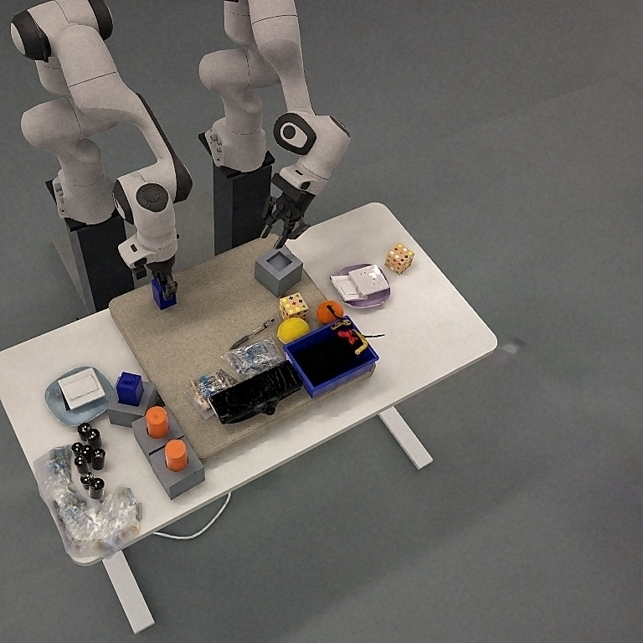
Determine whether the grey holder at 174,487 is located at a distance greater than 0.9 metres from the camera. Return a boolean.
true

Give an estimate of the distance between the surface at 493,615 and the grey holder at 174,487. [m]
1.21

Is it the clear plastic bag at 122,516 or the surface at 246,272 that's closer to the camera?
clear plastic bag at 122,516

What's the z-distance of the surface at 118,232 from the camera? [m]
2.30

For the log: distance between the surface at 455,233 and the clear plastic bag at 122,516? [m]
2.01

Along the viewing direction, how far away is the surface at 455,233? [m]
3.23

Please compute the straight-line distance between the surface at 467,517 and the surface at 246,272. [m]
1.14

